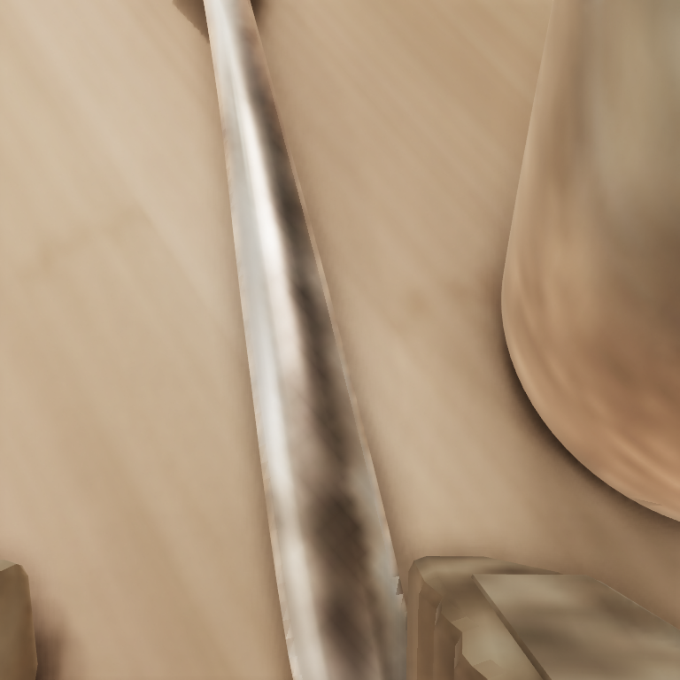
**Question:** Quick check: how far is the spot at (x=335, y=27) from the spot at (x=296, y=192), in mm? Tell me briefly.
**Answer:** 41 mm

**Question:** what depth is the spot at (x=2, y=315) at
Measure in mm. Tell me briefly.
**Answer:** Approximately 88 mm.

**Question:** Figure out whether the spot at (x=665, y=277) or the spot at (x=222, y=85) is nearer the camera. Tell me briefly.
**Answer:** The spot at (x=665, y=277) is the nearer one.

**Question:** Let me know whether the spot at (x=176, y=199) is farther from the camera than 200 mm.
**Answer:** no

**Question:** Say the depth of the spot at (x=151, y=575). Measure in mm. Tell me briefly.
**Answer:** About 76 mm.

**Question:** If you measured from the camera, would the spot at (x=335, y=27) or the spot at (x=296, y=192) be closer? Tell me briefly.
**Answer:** the spot at (x=296, y=192)

